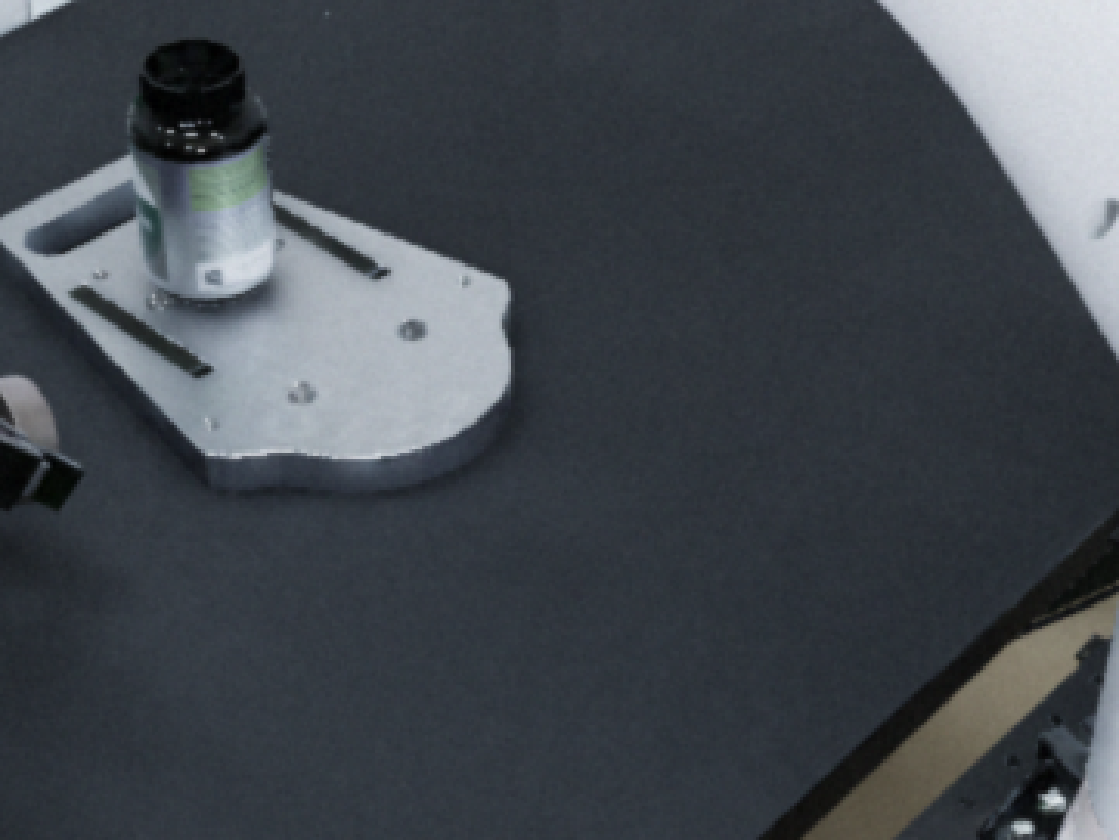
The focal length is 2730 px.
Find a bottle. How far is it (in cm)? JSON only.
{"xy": [178, 100], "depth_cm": 122.6}
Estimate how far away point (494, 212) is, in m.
1.400
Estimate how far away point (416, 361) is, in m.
1.270
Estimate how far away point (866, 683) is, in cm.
114.8
